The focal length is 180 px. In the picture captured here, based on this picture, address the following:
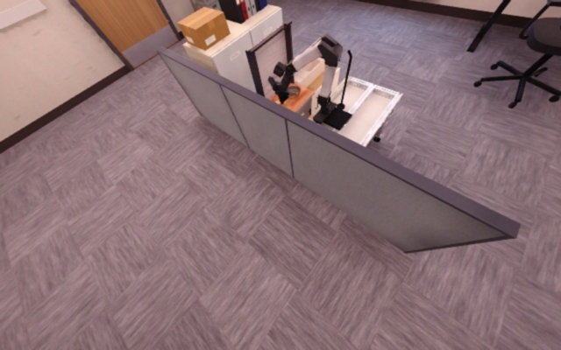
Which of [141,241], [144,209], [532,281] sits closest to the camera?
[532,281]

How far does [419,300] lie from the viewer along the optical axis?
3.688ft

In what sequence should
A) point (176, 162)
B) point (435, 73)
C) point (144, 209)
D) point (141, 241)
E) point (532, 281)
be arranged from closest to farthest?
point (532, 281), point (141, 241), point (144, 209), point (176, 162), point (435, 73)

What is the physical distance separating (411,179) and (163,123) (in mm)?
2541

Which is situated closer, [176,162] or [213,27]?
[213,27]

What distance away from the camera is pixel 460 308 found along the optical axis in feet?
3.56

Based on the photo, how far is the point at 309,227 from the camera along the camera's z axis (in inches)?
55.61

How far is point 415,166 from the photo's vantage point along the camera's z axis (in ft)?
5.04

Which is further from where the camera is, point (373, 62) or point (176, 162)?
point (373, 62)

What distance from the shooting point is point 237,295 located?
1.26 metres

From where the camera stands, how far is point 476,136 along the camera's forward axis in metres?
1.60

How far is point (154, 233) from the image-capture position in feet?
5.08

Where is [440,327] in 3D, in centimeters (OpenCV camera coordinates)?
(94.7, 90.6, 105.6)

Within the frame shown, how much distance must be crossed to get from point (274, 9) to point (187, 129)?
4.987 feet

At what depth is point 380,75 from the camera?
2108mm

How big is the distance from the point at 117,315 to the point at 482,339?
2354 mm

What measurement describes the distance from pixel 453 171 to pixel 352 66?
1.64 metres

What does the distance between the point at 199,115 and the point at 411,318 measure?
2.64 meters

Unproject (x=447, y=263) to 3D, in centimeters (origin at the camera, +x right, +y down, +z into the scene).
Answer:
(111.8, 59.6, 119.3)

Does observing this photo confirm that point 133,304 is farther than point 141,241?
No

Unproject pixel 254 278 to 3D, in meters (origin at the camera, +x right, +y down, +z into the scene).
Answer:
(-0.188, 0.754, 1.294)

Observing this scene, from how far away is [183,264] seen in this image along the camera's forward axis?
1400 millimetres

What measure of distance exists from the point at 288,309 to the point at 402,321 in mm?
698
